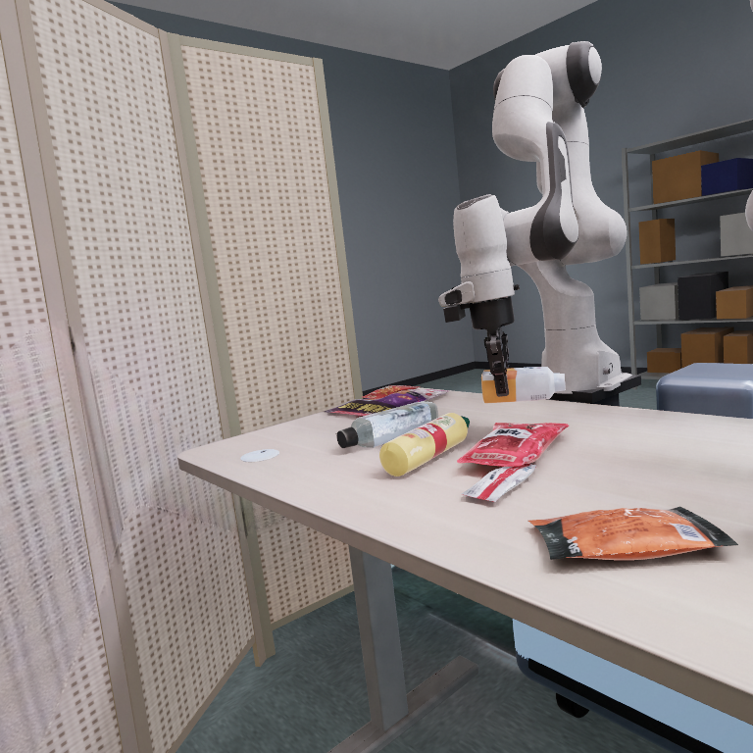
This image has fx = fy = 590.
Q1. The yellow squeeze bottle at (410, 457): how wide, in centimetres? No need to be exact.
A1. About 6 cm

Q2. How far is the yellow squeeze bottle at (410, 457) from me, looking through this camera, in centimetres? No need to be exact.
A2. About 91 cm

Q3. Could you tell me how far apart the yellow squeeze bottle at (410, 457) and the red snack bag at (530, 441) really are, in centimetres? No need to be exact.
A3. About 19 cm

